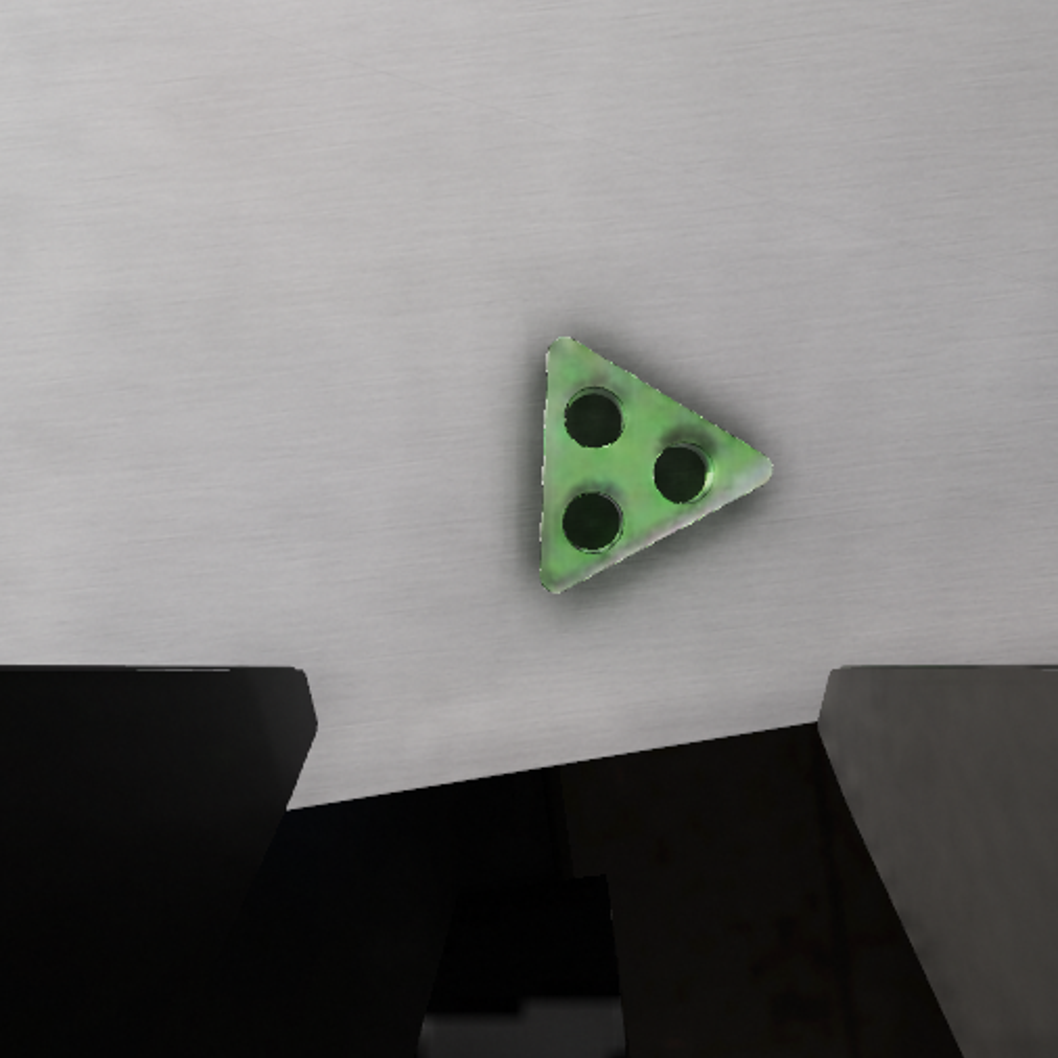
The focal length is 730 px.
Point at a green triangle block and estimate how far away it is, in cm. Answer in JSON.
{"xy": [642, 507], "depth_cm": 15.2}
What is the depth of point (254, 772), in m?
0.087
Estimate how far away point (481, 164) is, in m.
0.158
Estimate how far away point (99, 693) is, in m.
0.060
